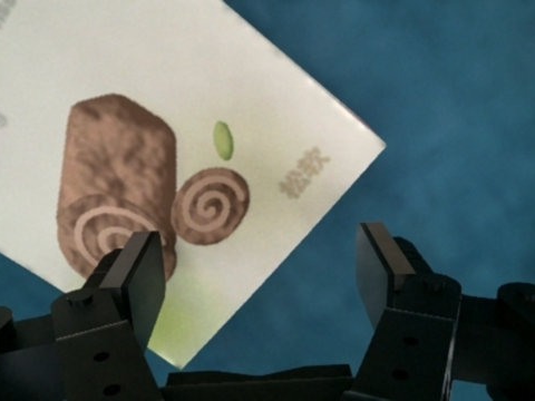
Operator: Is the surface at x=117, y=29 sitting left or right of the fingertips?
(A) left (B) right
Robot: (A)
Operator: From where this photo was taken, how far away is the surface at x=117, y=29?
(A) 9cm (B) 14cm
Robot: (B)
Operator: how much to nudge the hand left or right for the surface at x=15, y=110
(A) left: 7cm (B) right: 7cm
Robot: (A)
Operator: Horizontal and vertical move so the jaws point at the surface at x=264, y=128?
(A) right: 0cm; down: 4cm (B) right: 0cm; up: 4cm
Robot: (B)
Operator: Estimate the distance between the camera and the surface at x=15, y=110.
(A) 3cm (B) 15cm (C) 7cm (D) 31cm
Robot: (B)
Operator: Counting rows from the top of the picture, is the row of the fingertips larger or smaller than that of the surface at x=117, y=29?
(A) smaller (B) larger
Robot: (B)
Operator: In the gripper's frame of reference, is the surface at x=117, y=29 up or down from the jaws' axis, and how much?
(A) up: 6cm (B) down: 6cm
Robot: (A)
